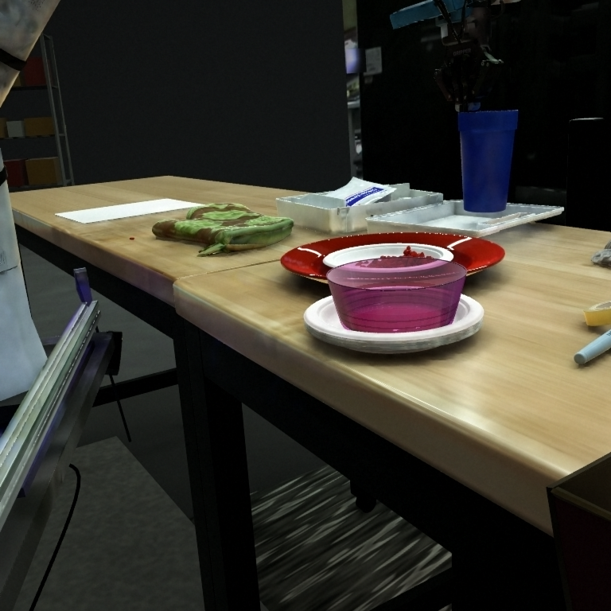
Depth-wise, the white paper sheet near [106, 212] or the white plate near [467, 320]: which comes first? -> white plate
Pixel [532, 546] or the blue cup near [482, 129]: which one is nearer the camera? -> pixel [532, 546]
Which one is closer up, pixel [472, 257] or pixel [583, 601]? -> pixel [583, 601]
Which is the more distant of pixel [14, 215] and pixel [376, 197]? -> pixel [14, 215]
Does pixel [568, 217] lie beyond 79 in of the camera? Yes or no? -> no
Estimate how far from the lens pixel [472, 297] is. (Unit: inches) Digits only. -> 27.5
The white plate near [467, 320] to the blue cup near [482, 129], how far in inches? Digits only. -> 21.3
